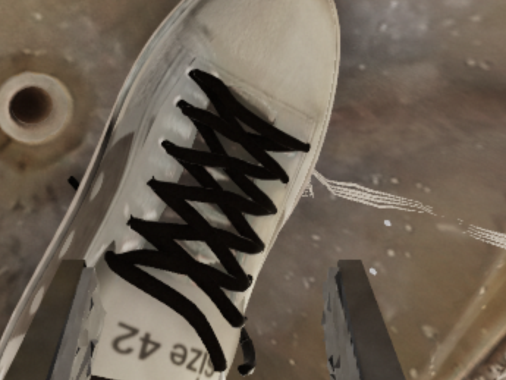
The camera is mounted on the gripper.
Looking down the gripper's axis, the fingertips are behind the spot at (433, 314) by 167 mm.
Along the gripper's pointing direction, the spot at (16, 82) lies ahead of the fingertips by 219 mm.
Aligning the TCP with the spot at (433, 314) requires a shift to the right.
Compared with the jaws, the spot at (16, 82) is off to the left.
